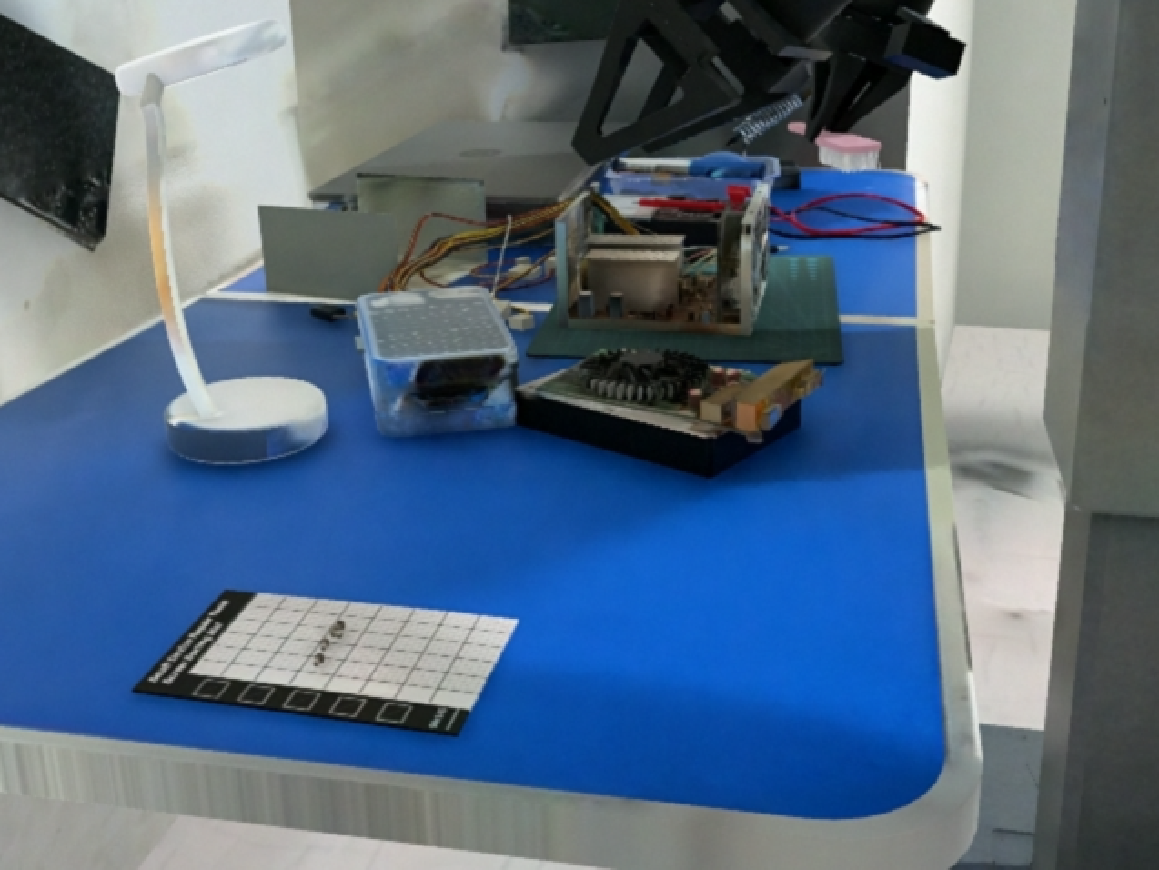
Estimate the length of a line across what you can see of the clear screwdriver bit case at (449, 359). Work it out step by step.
Actual span ≈ 9.0 cm
Edges: (365, 367), (516, 353)
Span in pixels = √((516 − 365)² + (367 − 353)²) = 152 px
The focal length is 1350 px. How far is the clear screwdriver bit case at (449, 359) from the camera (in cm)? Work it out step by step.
Distance = focal length × actual span / span in pixels = 1350 × 9.0 / 152 = 79.9 cm
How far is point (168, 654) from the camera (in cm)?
57.8
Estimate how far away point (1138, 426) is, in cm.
80.4
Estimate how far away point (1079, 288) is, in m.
0.83
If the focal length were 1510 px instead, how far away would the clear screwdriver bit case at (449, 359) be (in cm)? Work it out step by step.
Distance = focal length × actual span / span in pixels = 1510 × 9.0 / 152 = 89.4 cm
